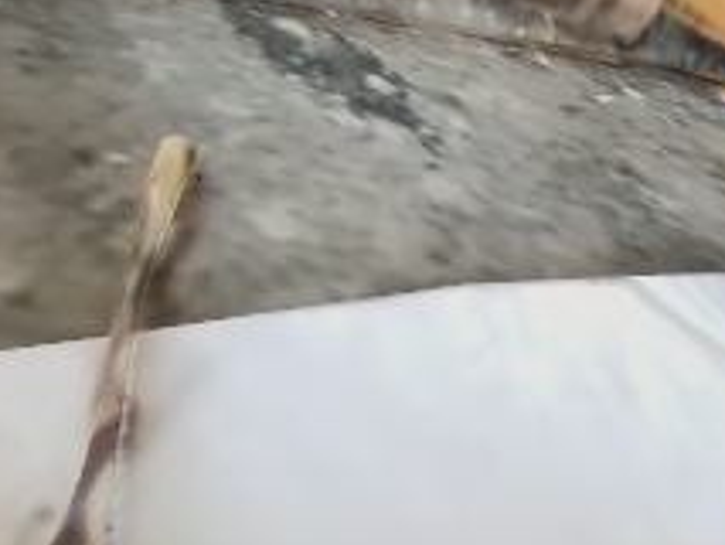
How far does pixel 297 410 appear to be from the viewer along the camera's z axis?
0.117 m

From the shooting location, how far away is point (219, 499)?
98 millimetres

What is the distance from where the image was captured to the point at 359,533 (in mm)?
102

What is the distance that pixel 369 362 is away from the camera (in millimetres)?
132

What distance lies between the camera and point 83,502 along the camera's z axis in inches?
3.02

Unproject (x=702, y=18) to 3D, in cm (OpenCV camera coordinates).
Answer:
(15.4, -11.4, 33.1)

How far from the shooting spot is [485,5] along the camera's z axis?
0.284 m

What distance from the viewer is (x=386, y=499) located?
4.29 inches

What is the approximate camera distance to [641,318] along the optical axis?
179mm

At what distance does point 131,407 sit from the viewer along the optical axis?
10.4cm

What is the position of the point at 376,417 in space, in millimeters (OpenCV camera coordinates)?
(1, 31, 122)
